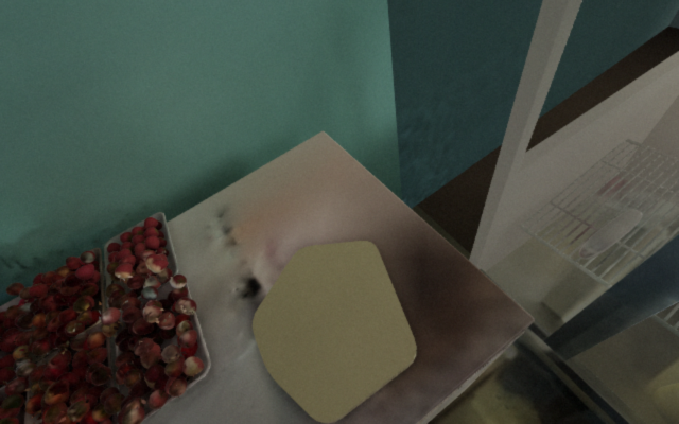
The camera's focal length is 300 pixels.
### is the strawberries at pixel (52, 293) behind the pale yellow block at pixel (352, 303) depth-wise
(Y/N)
Y

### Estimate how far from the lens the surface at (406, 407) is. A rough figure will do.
around 41 centimeters

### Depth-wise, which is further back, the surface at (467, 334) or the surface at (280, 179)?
the surface at (280, 179)

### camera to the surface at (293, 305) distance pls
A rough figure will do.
around 51 centimeters

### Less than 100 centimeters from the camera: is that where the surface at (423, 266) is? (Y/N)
Y

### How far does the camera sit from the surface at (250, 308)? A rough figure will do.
around 55 centimeters

